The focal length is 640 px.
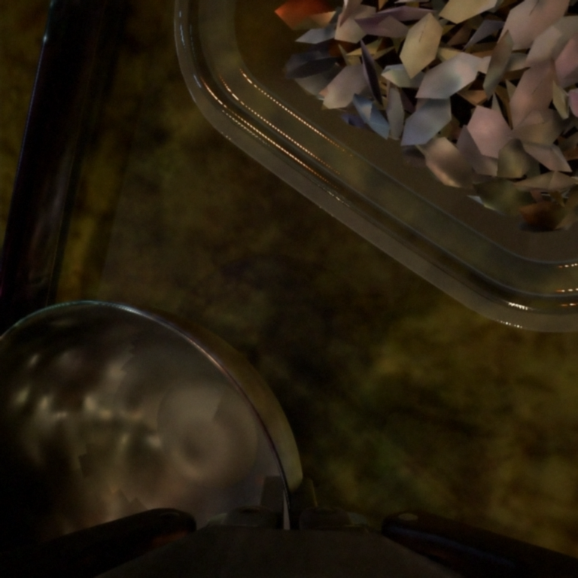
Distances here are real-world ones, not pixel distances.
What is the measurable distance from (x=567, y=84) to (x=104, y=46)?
173 millimetres

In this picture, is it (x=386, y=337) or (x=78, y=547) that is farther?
(x=386, y=337)

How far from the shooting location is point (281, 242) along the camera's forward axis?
0.783 ft

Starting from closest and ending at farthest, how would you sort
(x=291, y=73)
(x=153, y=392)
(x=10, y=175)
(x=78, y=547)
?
(x=78, y=547) < (x=291, y=73) < (x=153, y=392) < (x=10, y=175)

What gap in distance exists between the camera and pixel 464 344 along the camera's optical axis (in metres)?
0.222

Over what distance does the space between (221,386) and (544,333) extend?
116mm

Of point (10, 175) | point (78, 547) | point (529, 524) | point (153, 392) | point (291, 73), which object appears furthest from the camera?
point (10, 175)

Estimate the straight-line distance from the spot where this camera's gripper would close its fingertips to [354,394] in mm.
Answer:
59

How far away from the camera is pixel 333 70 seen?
0.196 metres

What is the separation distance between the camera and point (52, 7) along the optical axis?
21.9cm

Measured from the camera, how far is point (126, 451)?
0.252 metres

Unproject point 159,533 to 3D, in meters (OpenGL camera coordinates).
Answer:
(-0.027, -0.051, -0.133)

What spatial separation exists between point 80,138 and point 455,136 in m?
0.153

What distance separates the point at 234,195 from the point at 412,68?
0.290ft

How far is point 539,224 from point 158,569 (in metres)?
0.156

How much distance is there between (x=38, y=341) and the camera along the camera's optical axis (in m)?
0.213

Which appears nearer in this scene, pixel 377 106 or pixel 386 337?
pixel 377 106

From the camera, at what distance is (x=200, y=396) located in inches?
9.59

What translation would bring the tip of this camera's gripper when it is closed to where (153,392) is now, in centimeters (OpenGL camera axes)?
(-5.2, 2.5, -5.9)

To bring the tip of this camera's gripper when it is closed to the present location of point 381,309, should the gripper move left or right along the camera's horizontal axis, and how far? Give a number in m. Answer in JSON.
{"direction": "right", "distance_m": 0.034}

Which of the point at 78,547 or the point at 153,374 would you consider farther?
the point at 153,374

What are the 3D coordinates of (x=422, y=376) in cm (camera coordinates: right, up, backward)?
(4.8, -3.1, -22.8)

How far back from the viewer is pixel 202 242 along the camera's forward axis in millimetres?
249

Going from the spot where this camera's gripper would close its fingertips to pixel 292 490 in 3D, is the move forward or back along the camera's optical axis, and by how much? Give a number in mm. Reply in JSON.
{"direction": "back", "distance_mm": 20}

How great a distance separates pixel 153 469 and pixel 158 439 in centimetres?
1.2

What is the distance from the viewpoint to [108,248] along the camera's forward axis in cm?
26.4

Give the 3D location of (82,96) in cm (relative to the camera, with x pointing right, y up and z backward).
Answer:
(-7.9, 7.3, -24.4)
